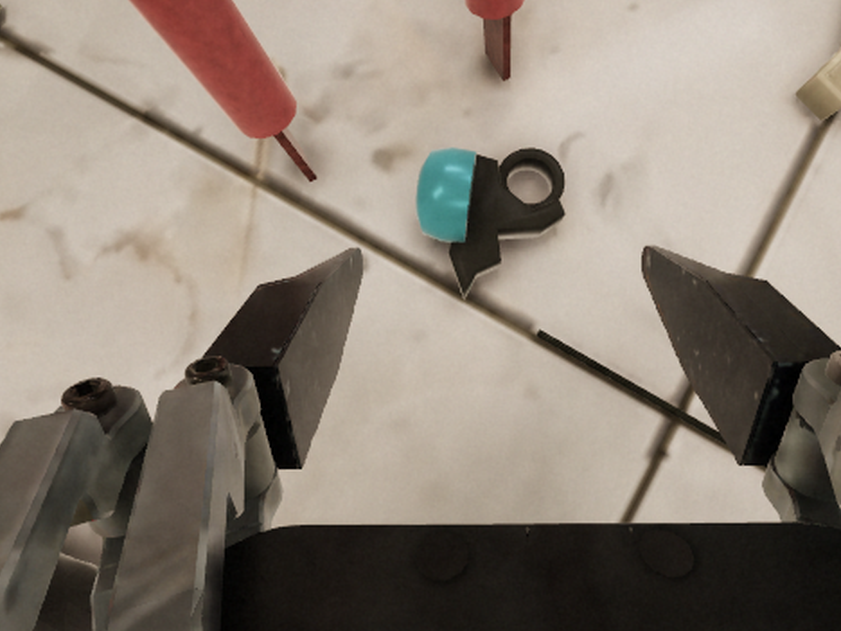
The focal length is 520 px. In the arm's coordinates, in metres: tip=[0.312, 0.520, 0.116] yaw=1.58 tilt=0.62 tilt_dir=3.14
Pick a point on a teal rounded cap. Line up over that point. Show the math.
Teal rounded cap: at (448, 205)
Going straight down, the gripper lands at: (491, 287)
Error right in the picture ≈ -0.015 m
Error up in the picture ≈ 0.022 m
Picture right, in the arm's axes = (cos(yaw), sin(yaw)) = (cos(1.58), sin(1.58)) = (-0.009, 1.000)
Picture up, in the arm's axes = (-sin(yaw), cos(yaw)) = (-1.000, -0.009)
Move = error right × picture right + error up × picture up = -0.015 × (-0.009, 1.000) + 0.022 × (-1.000, -0.009) = (-0.022, -0.015) m
Target = tip + move = (0.312, 0.520) + (-0.022, -0.015) = (0.290, 0.505) m
Length of the move = √((-0.022)² + (-0.015)²) = 0.027 m
Lined up to begin with (within 0.02 m)? 0.027 ≥ 0.02, so no
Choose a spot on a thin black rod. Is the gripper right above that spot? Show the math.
Thin black rod: at (597, 367)
Going straight down, the gripper lands at: (491, 287)
Error right in the picture ≈ 0.038 m
Error up in the picture ≈ -0.030 m
Picture right, in the arm's axes = (cos(yaw), sin(yaw)) = (cos(1.58), sin(1.58)) = (-0.009, 1.000)
Picture up, in the arm's axes = (-sin(yaw), cos(yaw)) = (-1.000, -0.009)
Move = error right × picture right + error up × picture up = 0.038 × (-0.009, 1.000) + (-0.030) × (-1.000, -0.009) = (0.030, 0.038) m
Target = tip + move = (0.312, 0.520) + (0.030, 0.038) = (0.342, 0.558) m
Length of the move = √(0.030² + 0.038²) = 0.048 m
Lined up (within 0.02 m)? 0.048 ≥ 0.02, so no
